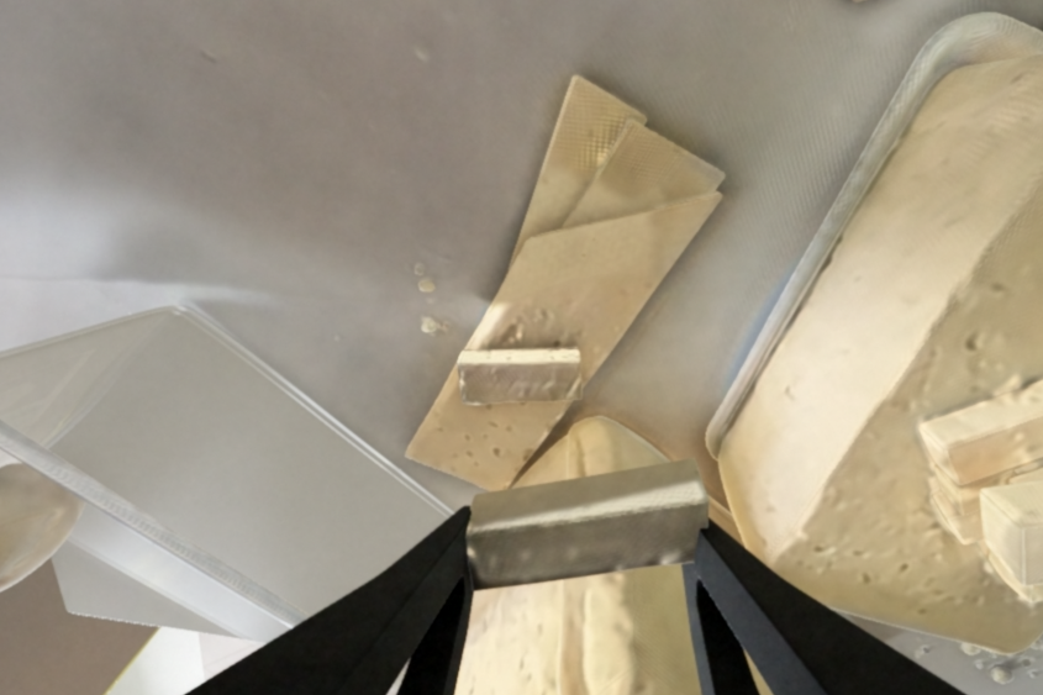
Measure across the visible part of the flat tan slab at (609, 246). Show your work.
Physical size ≈ 5.9 cm
Edge pixels: (527, 214), (668, 270)
Size in the image = √((668 − 527)² + (270 − 214)²) = 152 px
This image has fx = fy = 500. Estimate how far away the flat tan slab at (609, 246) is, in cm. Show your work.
Depth = focal length × physical size / size in the image = 500 × 5.9 / 152 = 19.4 cm
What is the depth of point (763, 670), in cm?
6.8
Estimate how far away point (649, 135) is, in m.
0.174
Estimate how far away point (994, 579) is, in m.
0.163
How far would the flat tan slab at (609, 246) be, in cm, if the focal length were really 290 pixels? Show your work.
Depth = focal length × physical size / size in the image = 290 × 5.9 / 152 = 11.3 cm
